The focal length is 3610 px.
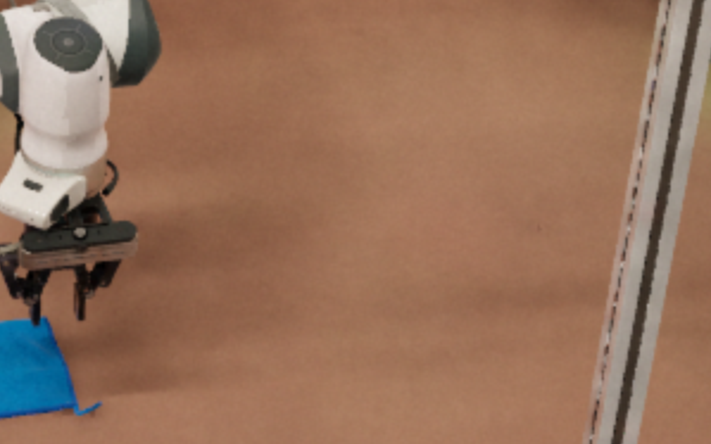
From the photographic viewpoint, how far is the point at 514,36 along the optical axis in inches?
172.51

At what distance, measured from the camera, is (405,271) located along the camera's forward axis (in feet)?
13.147

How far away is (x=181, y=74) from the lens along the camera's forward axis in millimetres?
4259

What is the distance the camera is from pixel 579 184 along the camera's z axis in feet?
13.657

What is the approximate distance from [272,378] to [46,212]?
1.223ft

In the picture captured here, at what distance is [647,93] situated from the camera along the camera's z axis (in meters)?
3.143

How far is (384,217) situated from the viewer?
13.388 ft

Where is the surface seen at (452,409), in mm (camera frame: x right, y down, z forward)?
(103, 199, 3832)

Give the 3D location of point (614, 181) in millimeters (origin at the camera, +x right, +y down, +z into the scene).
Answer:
(298, -46, 4173)

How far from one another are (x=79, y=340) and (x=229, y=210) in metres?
0.290

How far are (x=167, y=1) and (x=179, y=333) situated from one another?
0.623 m

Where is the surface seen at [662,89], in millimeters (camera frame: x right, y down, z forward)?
(262, -114, 3107)

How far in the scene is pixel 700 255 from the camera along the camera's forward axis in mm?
4080

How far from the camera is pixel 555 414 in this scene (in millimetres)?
3842

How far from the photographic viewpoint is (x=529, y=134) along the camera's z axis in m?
4.229
